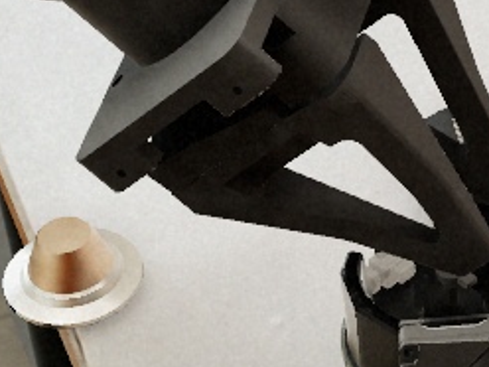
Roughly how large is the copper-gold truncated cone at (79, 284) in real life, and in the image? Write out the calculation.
Real span ≈ 3.5 cm
Edges: (32, 240), (113, 315)
Span in pixels = sqrt((113 - 32)^2 + (315 - 240)^2) = 110 px
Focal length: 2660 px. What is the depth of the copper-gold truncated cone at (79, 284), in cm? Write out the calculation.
Distance = focal length * real span / span in pixels = 2660 * 3.5 / 110 = 84.6 cm
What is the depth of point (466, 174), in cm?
70.9
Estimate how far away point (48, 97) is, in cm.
93.3
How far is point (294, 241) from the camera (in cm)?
86.4
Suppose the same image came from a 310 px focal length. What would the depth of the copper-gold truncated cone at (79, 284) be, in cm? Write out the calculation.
Distance = focal length * real span / span in pixels = 310 * 3.5 / 110 = 9.9 cm
